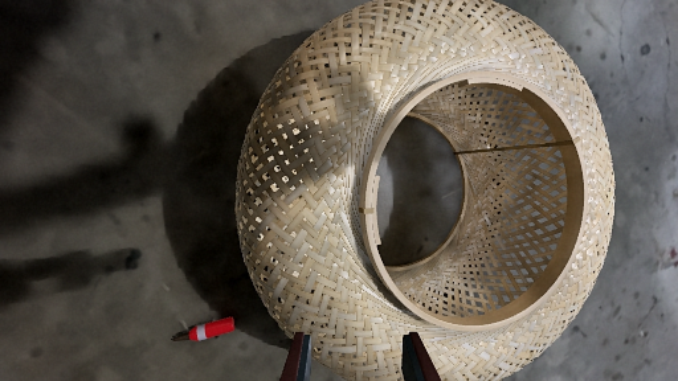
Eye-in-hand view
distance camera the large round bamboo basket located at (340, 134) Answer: The camera is 258 millimeters from the large round bamboo basket located at (340, 134).
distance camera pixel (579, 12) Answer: The camera is 530 millimeters from pixel (579, 12).
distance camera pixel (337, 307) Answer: The camera is 267 millimeters from pixel (337, 307).
